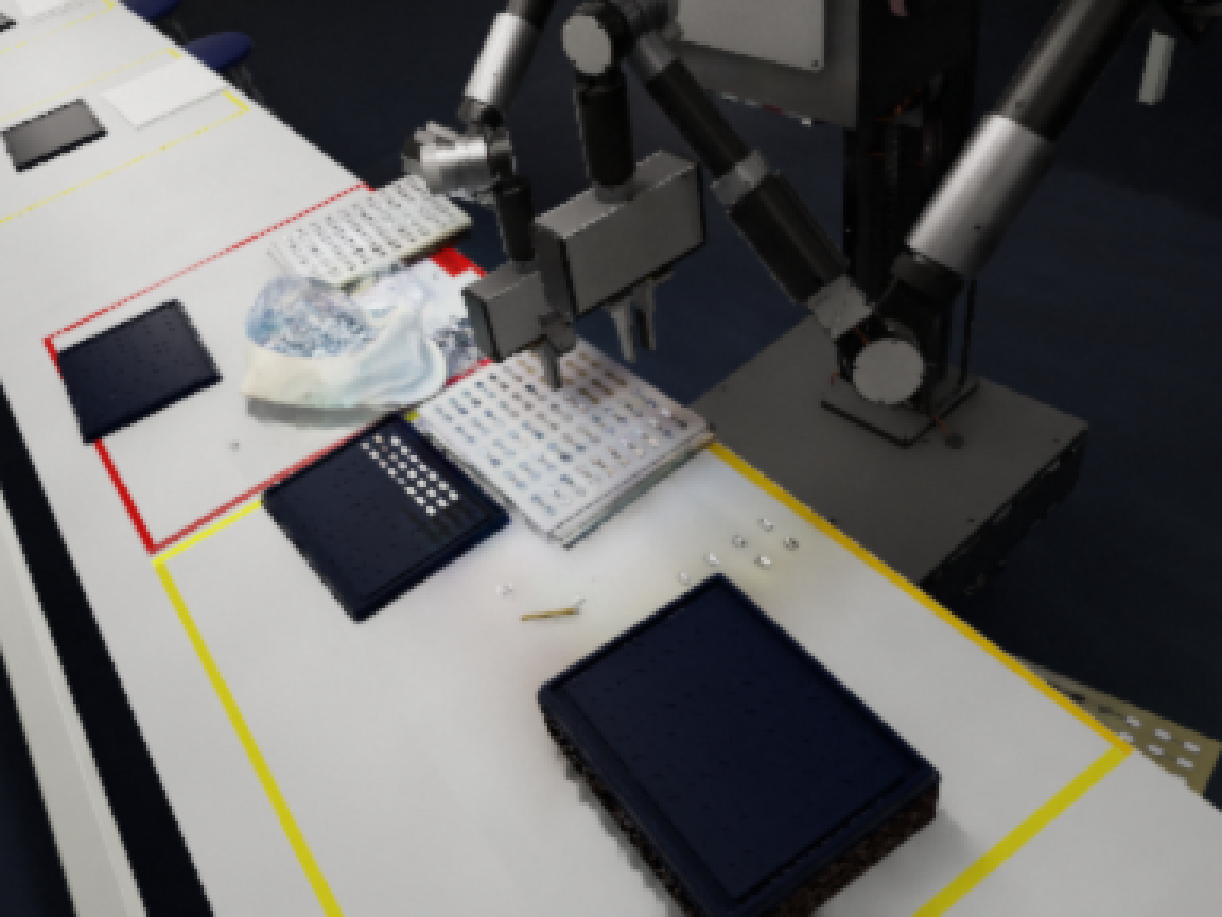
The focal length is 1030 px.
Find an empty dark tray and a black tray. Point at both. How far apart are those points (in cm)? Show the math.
Empty dark tray: pixel (701, 721), depth ≈ 83.2 cm
Black tray: pixel (147, 377), depth ≈ 147.5 cm
Difference in the image plane ≈ 74.2 cm
Depth difference = 147.5 − 83.2 = 64.3 cm
Straight-line distance = √(difference in the image plane² + depth difference²) = √(74.2² + 64.3²) = 98.2 cm
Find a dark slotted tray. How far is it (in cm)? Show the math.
Pixel: (351, 507)
Edge pixels: (305, 561), (454, 462)
Span in pixels = √((454 − 305)² + (561 − 462)²) = 179 px
Actual span ≈ 20.3 cm
Distance = focal length × actual span ÷ span in pixels = 1030 × 20.3 ÷ 179 = 116.8 cm
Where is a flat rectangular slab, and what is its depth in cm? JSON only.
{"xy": [501, 431], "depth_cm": 120.9}
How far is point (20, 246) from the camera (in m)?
1.91
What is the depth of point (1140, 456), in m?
1.95
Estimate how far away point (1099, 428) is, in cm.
202.0
